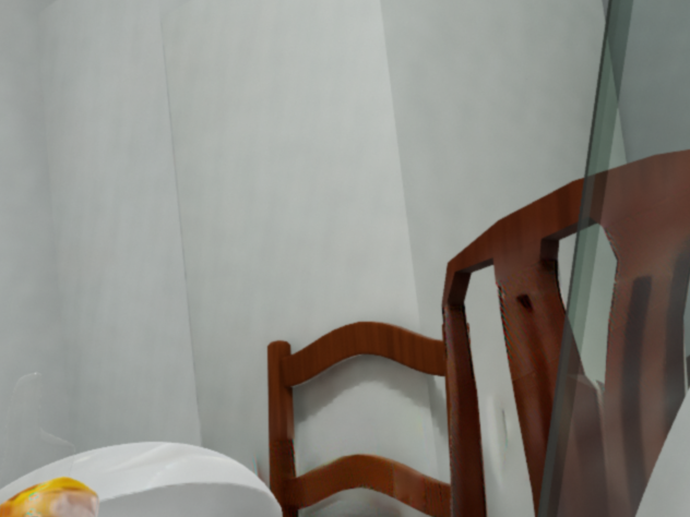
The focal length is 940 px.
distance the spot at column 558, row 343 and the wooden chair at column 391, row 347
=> 753 mm
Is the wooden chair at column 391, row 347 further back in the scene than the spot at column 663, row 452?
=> yes
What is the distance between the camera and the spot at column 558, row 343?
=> 734 mm
